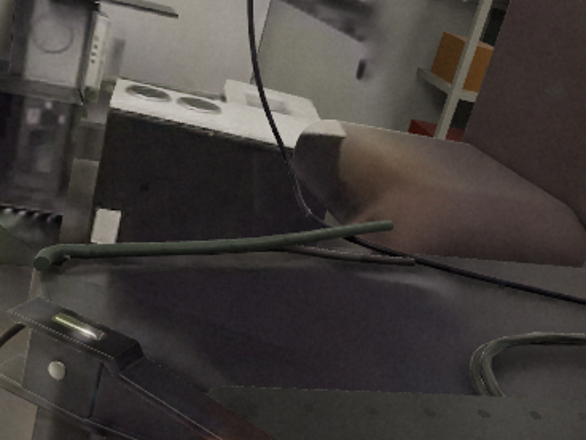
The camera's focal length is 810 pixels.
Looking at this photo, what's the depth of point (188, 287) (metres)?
0.38 m
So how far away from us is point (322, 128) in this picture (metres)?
1.63 m
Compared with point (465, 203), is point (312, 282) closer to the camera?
yes
